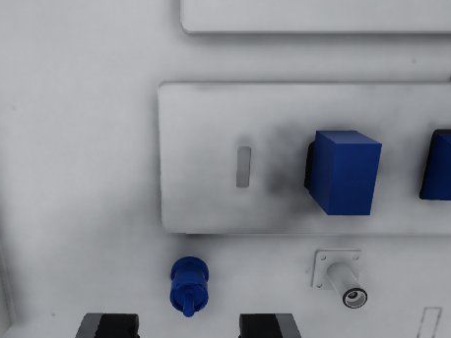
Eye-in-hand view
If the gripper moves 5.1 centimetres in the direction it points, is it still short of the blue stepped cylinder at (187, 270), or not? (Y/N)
N.
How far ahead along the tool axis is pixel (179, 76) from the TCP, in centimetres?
3.2 centimetres.
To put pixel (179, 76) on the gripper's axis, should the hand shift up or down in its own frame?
Up.
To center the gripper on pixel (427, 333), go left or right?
Right.
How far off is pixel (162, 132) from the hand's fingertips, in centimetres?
6.0 centimetres.
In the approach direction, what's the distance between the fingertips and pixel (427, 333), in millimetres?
31 millimetres.
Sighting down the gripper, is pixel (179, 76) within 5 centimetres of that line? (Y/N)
N.
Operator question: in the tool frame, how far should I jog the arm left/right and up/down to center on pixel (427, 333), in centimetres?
Right: 9.9 centimetres and down: 3.3 centimetres.
